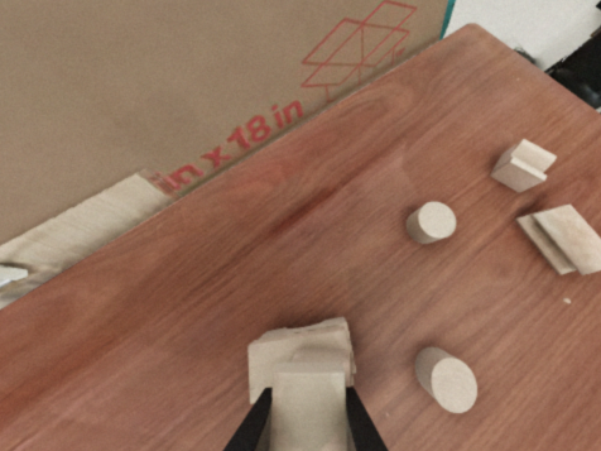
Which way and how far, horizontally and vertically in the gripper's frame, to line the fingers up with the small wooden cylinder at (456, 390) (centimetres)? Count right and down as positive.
9.0, 4.4

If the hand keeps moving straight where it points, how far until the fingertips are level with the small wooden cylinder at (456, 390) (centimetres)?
4.2

